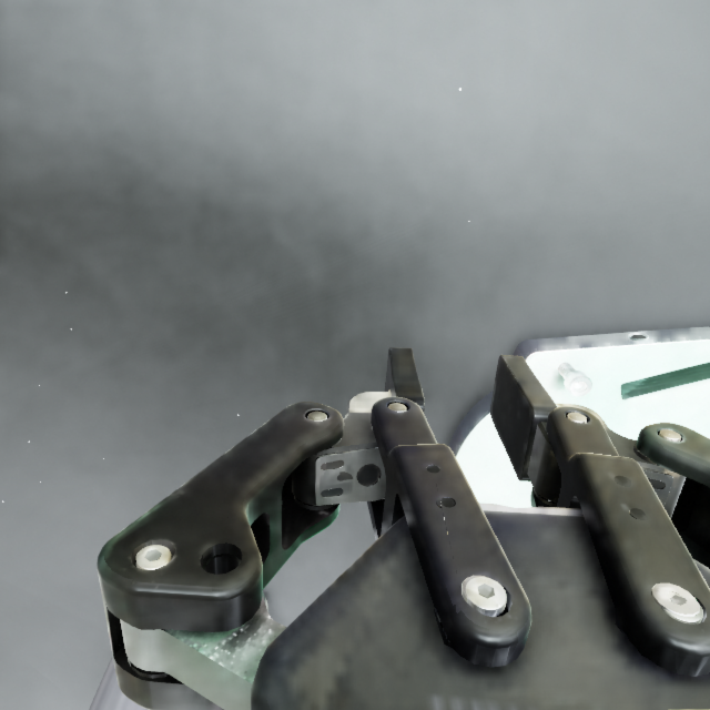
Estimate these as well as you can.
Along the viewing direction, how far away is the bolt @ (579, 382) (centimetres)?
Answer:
28.6
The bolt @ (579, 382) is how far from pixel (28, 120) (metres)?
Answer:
0.321
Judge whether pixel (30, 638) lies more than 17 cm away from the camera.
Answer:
Yes
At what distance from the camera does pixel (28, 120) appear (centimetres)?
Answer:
27.7
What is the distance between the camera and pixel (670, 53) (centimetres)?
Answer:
26.3
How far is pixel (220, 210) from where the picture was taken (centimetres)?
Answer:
29.4
